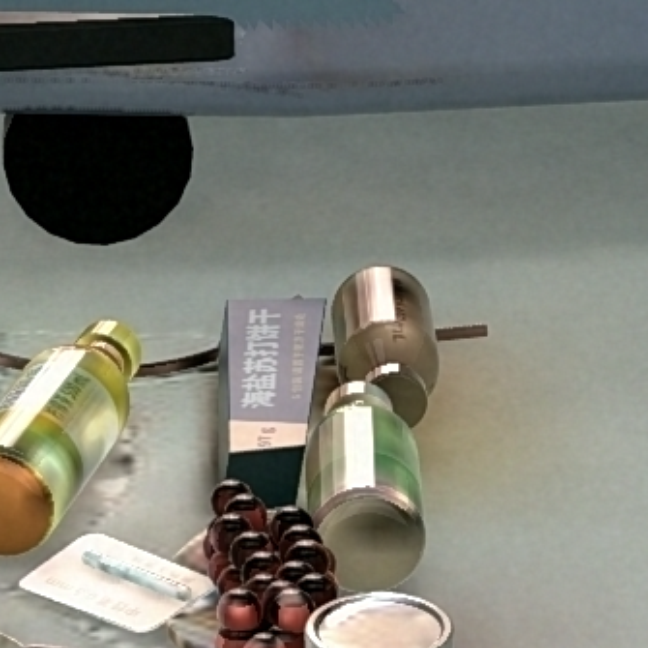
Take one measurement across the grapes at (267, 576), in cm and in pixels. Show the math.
Actual size: about 6.6 cm
Opposite edges: (213, 583), (336, 568)
Apparent size = sqrt((336 - 213)^2 + (583 - 568)^2) = 124 px
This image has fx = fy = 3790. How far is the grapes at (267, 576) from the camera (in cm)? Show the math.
Distance = focal length * actual size / apparent size = 3790 * 6.6 / 124 = 201.7 cm
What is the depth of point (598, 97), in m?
2.313
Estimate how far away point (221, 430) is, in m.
2.131
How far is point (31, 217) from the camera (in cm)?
238.6
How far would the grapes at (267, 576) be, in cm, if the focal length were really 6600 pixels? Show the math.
Distance = focal length * actual size / apparent size = 6600 * 6.6 / 124 = 351.3 cm
